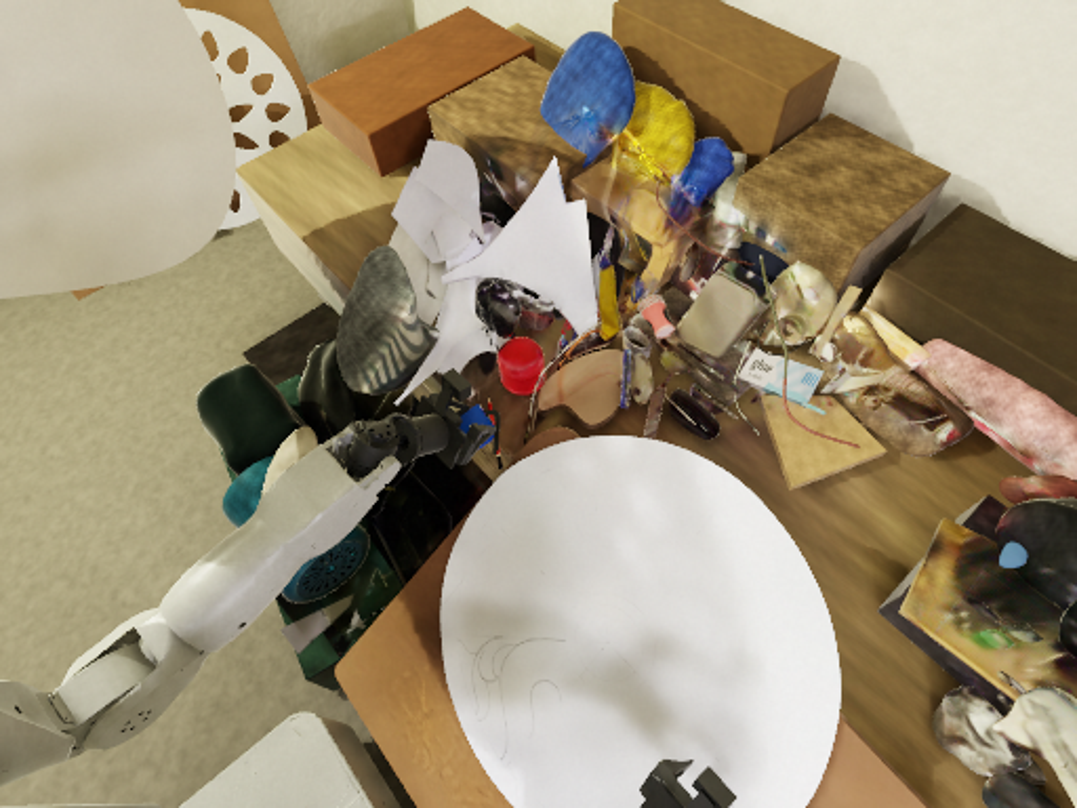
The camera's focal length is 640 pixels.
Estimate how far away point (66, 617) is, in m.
1.52
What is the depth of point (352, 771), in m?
1.10
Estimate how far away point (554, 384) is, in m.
1.18
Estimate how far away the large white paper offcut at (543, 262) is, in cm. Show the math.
Actual span ~ 25.0 cm
Endpoints: (504, 226), (597, 314)
Apparent span = sqrt((597 - 504)**2 + (314 - 226)**2) = 128 px
Depth = focal length * actual span / apparent span = 640 * 25.0 / 128 = 125.0 cm
